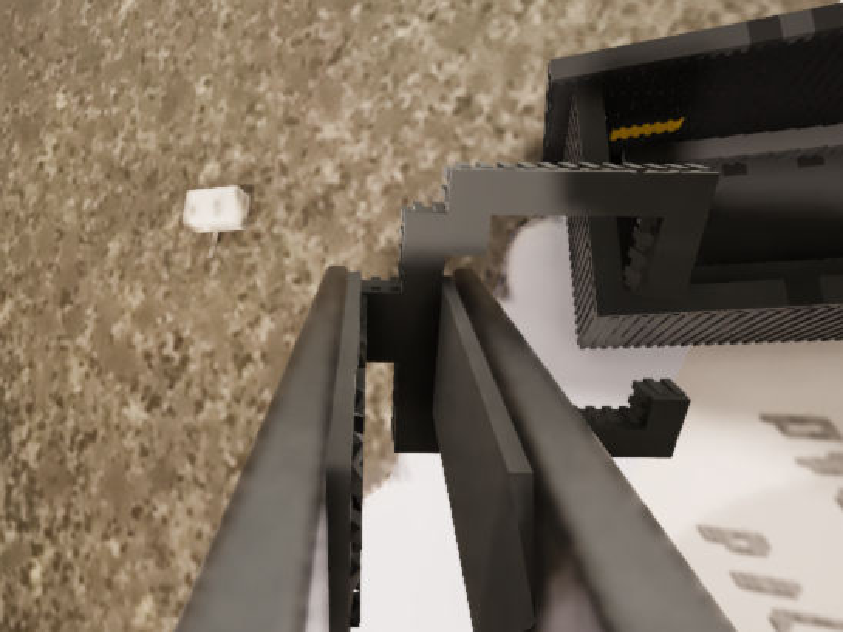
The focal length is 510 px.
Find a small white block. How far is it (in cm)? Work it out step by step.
Pixel: (208, 206)
Endpoints: (193, 230), (241, 189)
Span in pixels = sqrt((241 - 193)^2 + (230 - 189)^2) = 63 px
True span: about 2.8 cm
Distance = focal length * true span / span in pixels = 510 * 2.8 / 63 = 22.7 cm
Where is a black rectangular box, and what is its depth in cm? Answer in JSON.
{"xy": [672, 252], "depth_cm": 7.7}
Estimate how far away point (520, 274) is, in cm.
17.5
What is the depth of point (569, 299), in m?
0.169
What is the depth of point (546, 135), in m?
0.161
